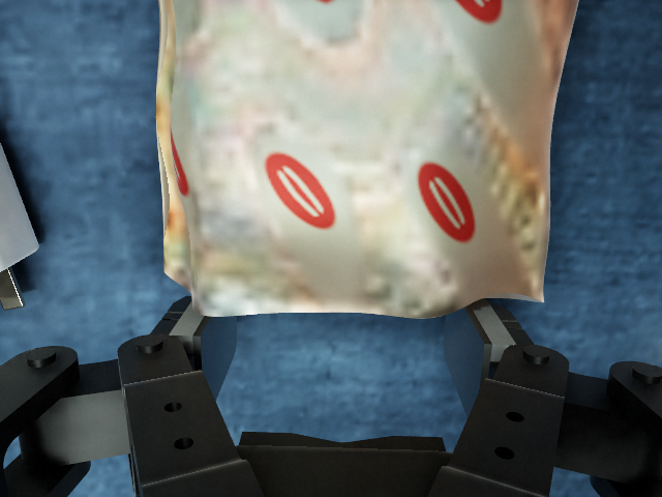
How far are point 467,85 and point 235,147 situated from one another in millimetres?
46

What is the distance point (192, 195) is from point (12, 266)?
82 millimetres

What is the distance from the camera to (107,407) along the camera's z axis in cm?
10.4

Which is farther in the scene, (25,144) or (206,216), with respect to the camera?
(25,144)

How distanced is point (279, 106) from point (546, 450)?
7.3 cm

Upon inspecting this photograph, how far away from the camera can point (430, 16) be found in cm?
10.1

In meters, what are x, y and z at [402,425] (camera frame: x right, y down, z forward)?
(0.023, 0.055, 0.176)

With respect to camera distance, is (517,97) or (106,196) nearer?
(517,97)

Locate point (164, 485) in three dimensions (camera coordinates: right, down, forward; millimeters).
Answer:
(-18, 26, 62)

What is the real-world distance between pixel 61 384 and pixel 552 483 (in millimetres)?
154

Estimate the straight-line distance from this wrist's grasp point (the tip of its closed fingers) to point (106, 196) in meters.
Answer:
0.073

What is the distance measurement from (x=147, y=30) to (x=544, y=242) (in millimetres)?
110

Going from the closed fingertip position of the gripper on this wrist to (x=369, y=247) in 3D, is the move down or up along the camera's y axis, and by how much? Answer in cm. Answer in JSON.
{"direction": "up", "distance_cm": 1.9}

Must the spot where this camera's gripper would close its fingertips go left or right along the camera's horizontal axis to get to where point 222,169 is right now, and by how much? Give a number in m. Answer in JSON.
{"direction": "left", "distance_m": 0.024}

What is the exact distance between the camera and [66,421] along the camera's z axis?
10.2cm

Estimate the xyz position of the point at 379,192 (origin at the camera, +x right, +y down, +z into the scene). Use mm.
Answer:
(9, -11, 110)

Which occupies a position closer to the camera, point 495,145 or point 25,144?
point 495,145

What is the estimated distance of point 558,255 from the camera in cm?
15.9

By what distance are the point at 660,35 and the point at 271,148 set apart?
106mm

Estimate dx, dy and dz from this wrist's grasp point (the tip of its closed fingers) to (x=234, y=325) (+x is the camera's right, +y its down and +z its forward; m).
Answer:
(-0.029, 0.002, 0.001)

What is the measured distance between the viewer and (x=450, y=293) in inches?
4.66

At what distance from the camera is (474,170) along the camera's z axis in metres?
0.112

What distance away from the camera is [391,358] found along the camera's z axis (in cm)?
16.9

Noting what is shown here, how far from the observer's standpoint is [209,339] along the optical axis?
0.124 meters

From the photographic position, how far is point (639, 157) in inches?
5.93
